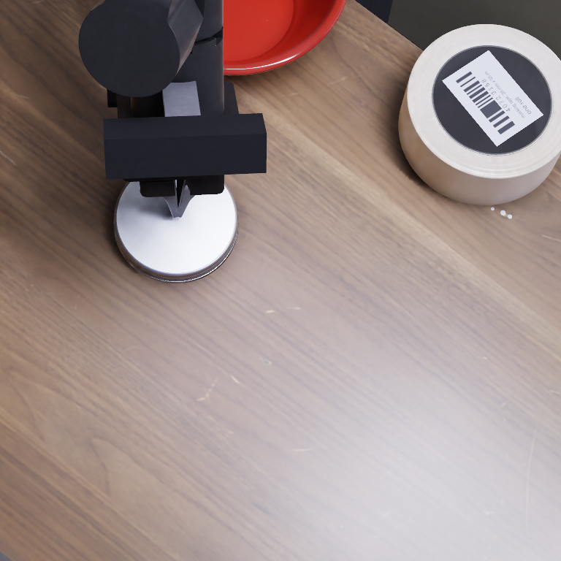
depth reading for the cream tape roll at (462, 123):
1.04 metres
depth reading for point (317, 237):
1.06 metres
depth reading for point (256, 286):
1.05 metres
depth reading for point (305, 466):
1.01 metres
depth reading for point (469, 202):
1.07 metres
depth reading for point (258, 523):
0.99 metres
